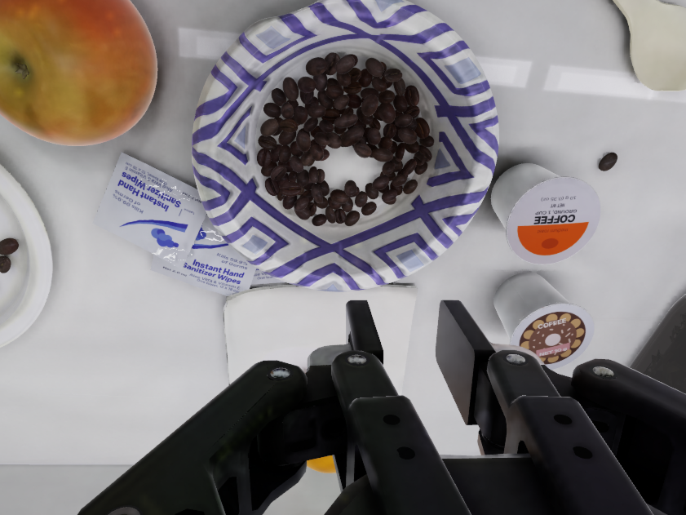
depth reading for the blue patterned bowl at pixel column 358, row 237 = 0.307m.
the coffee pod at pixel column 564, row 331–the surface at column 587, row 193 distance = 0.086m.
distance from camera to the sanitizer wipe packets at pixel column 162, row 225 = 0.296m.
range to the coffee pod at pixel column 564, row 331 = 0.312m.
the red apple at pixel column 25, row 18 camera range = 0.188m.
